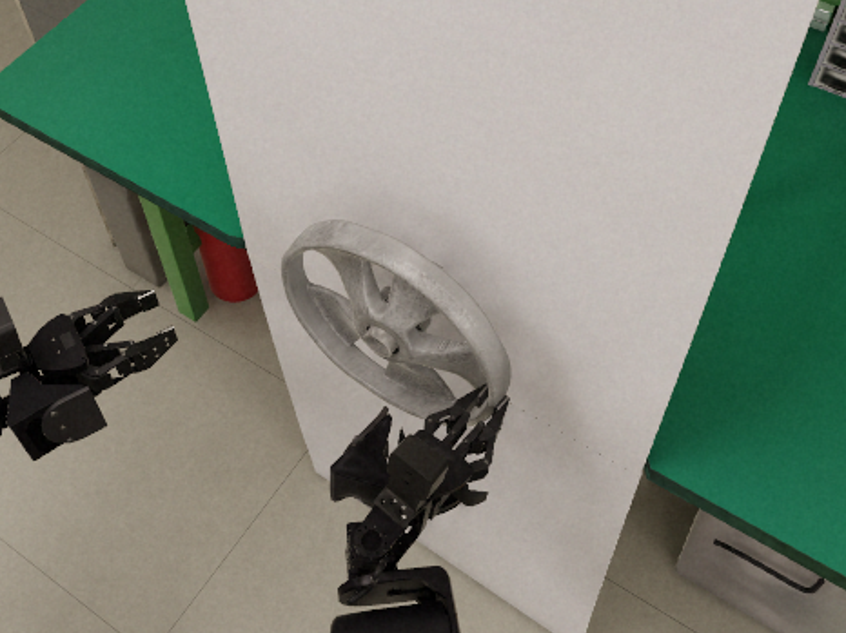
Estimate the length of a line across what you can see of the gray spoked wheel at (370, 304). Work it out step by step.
Actual size ≈ 28.0 cm
Edge pixels: (290, 244), (499, 400)
Apparent size = √((499 − 290)² + (400 − 244)²) = 261 px
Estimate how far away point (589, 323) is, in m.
1.09
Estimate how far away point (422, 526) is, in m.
1.05
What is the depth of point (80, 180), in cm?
267.7
